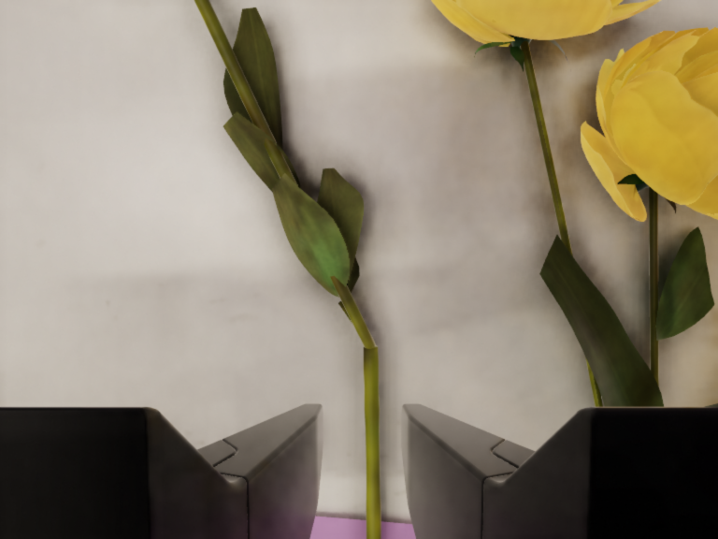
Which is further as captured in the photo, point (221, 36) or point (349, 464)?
point (349, 464)

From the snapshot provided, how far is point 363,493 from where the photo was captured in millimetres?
146

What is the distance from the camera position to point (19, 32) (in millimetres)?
128

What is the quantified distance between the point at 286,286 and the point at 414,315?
0.038m

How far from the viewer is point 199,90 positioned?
129 mm

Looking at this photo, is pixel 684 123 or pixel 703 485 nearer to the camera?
pixel 703 485

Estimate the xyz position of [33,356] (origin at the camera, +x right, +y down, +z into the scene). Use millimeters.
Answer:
(-98, 26, 142)

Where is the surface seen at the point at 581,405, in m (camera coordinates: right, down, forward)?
(0.066, 0.041, 0.140)

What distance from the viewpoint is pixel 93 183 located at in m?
0.133

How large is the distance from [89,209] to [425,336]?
0.104 meters

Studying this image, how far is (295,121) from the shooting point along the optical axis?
0.130 meters

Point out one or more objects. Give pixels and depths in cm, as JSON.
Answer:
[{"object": "yellow rose stem", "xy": [678, 102], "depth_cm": 9.2}, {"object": "artificial flower stem", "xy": [339, 222], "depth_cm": 12.5}]

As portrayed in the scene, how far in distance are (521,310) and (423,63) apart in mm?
74

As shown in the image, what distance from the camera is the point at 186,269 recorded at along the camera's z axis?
13.7cm

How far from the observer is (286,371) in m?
0.141

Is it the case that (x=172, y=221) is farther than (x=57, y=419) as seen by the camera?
Yes

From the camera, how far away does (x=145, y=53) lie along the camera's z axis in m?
0.128

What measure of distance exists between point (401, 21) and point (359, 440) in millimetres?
120
